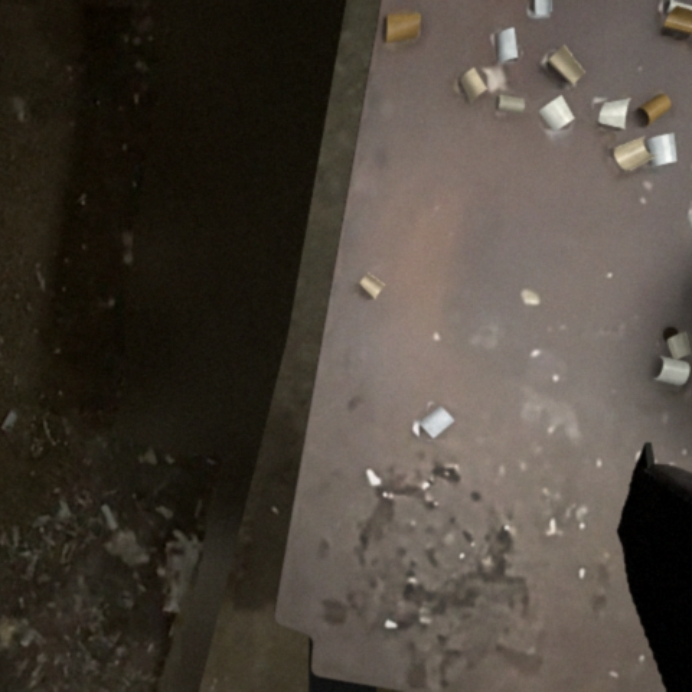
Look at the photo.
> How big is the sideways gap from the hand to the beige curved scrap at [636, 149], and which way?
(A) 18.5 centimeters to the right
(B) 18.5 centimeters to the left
(A)
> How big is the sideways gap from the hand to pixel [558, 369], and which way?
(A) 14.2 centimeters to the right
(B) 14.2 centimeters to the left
(A)
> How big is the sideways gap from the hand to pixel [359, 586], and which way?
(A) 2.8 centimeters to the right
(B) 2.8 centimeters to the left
(A)
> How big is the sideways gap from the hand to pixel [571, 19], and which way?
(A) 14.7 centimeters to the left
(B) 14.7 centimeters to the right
(B)
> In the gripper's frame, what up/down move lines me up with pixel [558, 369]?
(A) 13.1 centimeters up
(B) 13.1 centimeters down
(B)
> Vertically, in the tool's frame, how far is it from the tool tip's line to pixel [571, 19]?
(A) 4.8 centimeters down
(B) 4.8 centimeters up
(B)
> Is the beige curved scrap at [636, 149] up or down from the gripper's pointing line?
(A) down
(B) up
(A)
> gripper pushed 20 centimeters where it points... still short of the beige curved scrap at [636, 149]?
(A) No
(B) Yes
(B)
